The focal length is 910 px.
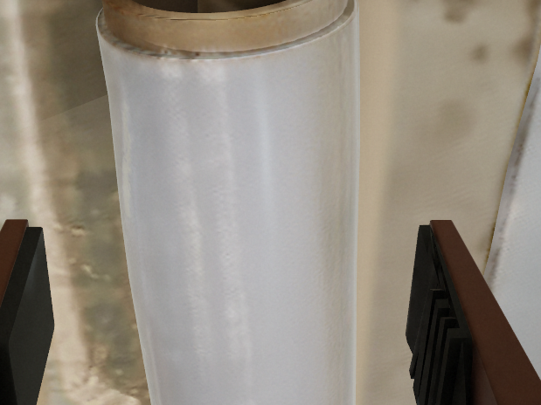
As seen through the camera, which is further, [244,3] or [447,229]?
[244,3]

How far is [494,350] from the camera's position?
146mm

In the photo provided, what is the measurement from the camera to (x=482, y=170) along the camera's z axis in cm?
34.2

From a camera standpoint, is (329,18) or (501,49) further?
(501,49)

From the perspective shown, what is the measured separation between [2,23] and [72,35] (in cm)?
2.4

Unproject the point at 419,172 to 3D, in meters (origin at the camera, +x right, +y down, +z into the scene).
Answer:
(0.055, -0.011, 0.342)

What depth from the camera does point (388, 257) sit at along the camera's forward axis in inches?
14.25

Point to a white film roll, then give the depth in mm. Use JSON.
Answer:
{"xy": [280, 214], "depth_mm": 261}

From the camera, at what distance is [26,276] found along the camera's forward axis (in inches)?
6.29

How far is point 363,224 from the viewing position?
35.4cm

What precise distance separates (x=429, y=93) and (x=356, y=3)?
0.231ft

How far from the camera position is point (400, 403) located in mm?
403

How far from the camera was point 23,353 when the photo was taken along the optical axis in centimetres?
15.6

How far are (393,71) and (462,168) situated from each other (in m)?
0.048

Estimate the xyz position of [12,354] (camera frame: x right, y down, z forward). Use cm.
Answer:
(-4.2, 2.5, 14.8)

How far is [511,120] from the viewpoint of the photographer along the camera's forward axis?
1.088ft

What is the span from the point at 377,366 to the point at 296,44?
0.628 ft

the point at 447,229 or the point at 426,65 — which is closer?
the point at 447,229
